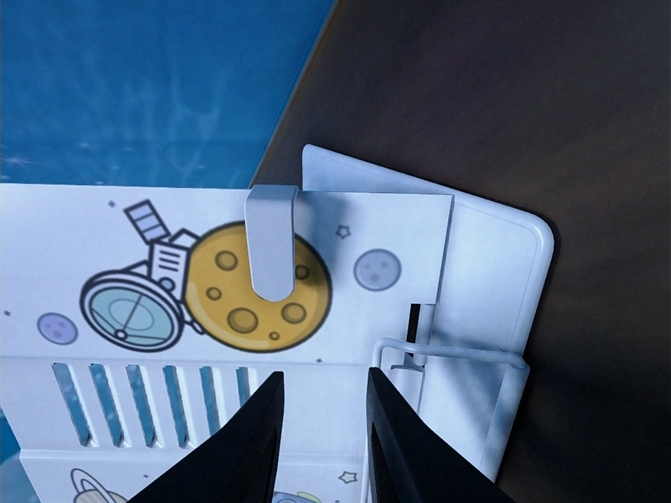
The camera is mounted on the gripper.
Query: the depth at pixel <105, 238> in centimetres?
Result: Looks like 13.1cm.
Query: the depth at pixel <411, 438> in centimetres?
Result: Looks like 6.8cm.
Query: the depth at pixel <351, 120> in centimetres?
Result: Looks like 18.5cm.
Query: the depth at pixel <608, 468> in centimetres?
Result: Looks like 10.1cm.
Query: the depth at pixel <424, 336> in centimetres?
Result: Looks like 14.9cm.
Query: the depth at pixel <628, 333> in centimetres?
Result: Looks like 9.1cm.
